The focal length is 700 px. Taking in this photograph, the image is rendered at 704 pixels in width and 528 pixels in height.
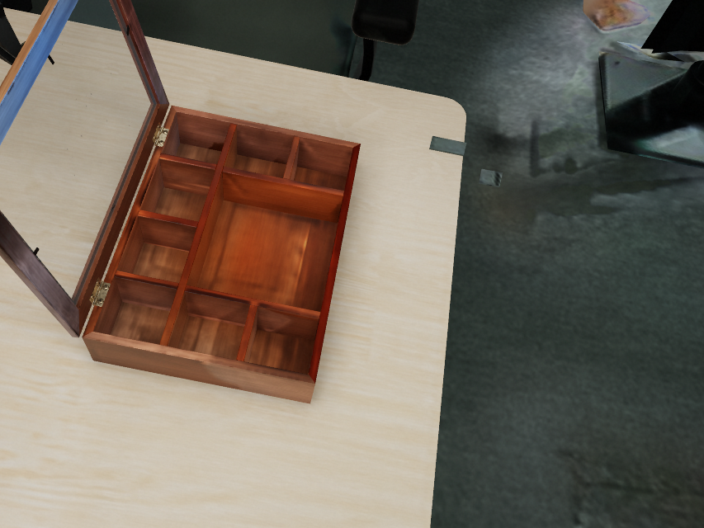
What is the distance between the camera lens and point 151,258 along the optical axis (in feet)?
2.16

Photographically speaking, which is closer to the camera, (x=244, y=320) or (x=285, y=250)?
(x=244, y=320)

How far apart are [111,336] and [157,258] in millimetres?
115

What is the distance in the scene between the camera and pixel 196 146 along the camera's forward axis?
0.73m

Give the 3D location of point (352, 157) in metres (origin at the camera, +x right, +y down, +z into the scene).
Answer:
(0.001, -0.105, 0.690)

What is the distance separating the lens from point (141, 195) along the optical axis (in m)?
0.64

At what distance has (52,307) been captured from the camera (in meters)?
0.51

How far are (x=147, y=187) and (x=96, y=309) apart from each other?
129 millimetres

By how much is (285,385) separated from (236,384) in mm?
47

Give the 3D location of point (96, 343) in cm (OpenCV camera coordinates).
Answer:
(-21.0, 6.5, 56.7)

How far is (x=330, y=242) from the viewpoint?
2.279 ft

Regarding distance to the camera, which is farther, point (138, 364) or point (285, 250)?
point (285, 250)

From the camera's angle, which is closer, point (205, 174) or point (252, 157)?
point (205, 174)

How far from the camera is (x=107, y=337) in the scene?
563 mm

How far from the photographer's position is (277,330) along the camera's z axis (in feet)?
2.07

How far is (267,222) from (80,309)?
21.0 centimetres

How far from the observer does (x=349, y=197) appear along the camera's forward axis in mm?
665
